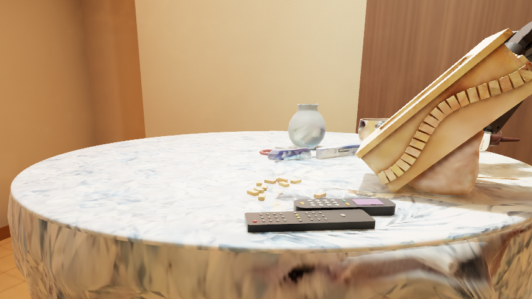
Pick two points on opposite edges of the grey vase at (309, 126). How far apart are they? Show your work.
Physical size ≈ 9.9 cm
Endpoints: (288, 126), (325, 126)
Size in pixels = 325 - 288 = 37 px
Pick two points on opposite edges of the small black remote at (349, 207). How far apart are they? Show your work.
Physical size ≈ 13.7 cm
Endpoints: (293, 207), (395, 207)
Size in pixels = 395 - 293 = 102 px
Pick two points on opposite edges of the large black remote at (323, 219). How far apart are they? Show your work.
Physical size ≈ 16.3 cm
Endpoints: (245, 222), (374, 218)
Size in pixels = sqrt((374 - 245)^2 + (222 - 218)^2) = 129 px
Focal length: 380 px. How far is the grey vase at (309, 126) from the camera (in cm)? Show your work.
Distance from the camera = focal length * physical size / size in pixels = 380 * 9.9 / 37 = 101.7 cm
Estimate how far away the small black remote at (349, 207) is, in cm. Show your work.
Distance from the camera = focal length * physical size / size in pixels = 380 * 13.7 / 102 = 51.0 cm
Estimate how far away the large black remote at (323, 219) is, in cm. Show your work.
Distance from the camera = focal length * physical size / size in pixels = 380 * 16.3 / 129 = 48.0 cm
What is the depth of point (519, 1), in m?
1.370
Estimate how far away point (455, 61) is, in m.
1.514
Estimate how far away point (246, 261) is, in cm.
43.9
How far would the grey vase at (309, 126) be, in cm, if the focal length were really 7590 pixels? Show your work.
Distance from the camera = focal length * physical size / size in pixels = 7590 * 9.9 / 37 = 2030.8 cm
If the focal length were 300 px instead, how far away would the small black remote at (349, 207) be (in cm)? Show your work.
Distance from the camera = focal length * physical size / size in pixels = 300 * 13.7 / 102 = 40.3 cm
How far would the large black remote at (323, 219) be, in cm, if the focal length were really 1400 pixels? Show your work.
Distance from the camera = focal length * physical size / size in pixels = 1400 * 16.3 / 129 = 176.9 cm
